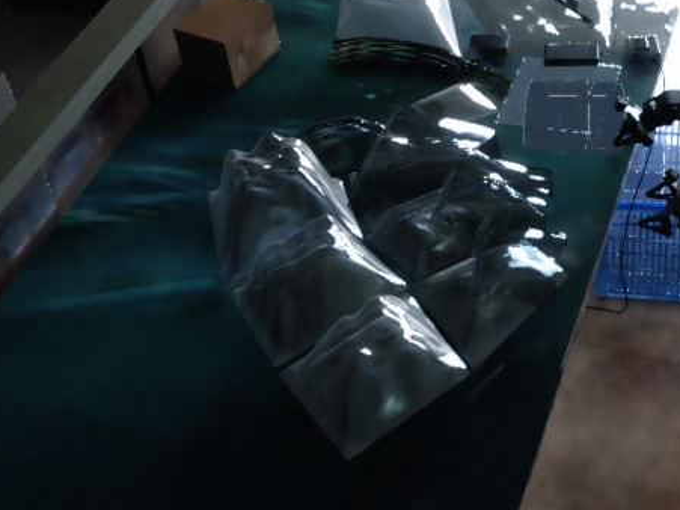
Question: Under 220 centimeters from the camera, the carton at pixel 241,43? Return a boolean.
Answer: False

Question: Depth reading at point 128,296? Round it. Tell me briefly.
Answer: The depth is 300 centimeters.

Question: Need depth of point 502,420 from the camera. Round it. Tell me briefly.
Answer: About 257 centimeters.

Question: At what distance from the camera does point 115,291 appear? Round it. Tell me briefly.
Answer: Roughly 302 centimeters from the viewpoint.

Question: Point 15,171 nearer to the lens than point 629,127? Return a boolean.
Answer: True

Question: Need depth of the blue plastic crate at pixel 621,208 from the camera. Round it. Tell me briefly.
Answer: Maybe 349 centimeters.

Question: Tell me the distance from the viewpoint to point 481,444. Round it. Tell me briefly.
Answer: 253 centimeters.

